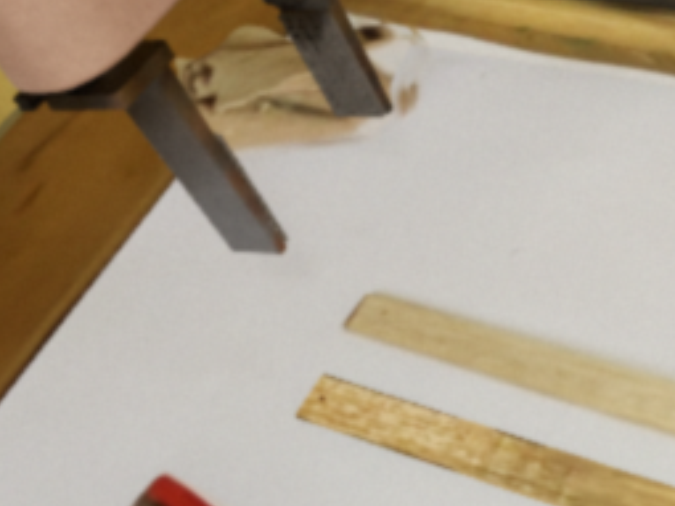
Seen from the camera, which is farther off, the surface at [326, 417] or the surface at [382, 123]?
surface at [382, 123]
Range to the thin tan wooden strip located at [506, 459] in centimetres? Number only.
56.7
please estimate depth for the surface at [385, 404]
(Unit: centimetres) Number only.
60.1
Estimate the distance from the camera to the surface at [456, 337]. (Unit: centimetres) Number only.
61.5
